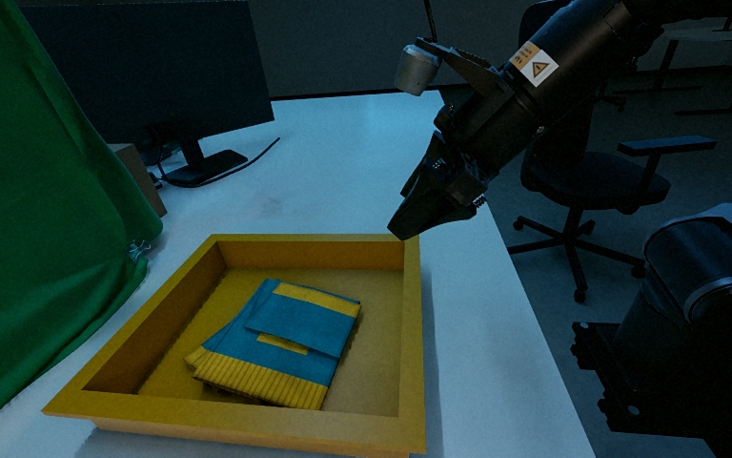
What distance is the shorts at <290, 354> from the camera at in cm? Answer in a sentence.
I'd say 37.5 centimetres.
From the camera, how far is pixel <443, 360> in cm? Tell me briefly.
Approximately 37.2 centimetres.
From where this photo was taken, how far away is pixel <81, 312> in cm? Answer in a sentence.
It's about 46.0 centimetres away.
